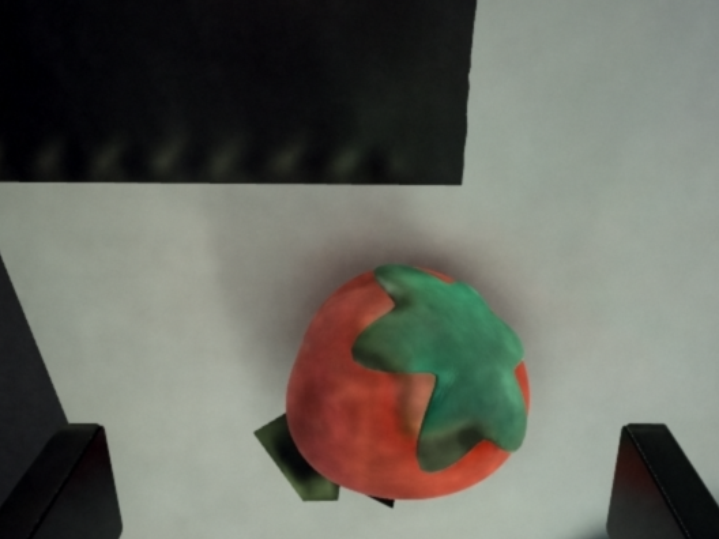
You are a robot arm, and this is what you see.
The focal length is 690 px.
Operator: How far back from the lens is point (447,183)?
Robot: Somewhere near 0.149 metres.
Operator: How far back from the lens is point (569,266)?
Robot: Somewhere near 0.161 metres.
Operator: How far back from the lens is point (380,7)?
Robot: Somewhere near 0.128 metres.
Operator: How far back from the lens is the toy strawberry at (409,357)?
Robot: Somewhere near 0.122 metres.
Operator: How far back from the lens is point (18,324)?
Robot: Somewhere near 1.185 metres.
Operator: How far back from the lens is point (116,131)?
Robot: Somewhere near 0.144 metres.
